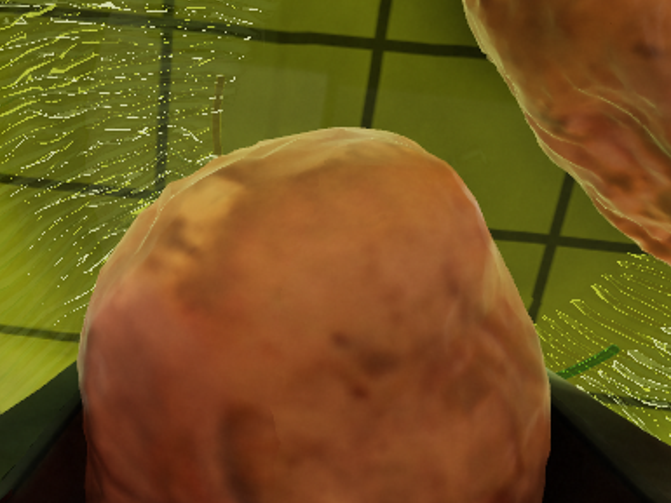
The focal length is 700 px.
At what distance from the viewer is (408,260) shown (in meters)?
0.071

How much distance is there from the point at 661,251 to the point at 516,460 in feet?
0.209

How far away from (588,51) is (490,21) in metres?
0.016

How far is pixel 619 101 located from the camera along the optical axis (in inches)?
3.96

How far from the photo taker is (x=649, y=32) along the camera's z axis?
88mm

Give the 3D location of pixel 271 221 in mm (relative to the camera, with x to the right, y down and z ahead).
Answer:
(-7, -3, 71)

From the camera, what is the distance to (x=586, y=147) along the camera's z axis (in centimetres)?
11.4

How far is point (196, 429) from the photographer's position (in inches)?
2.64

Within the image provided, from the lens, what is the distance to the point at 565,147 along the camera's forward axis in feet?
0.383

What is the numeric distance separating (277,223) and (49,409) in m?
0.039

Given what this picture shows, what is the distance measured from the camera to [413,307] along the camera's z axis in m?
0.069

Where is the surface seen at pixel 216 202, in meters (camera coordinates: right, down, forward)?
(-0.013, -0.005, 0.073)

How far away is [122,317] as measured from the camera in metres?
0.071

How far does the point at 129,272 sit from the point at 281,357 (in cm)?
2.1

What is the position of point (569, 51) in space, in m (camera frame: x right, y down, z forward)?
(0.030, -0.026, 0.098)

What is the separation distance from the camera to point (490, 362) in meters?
0.076
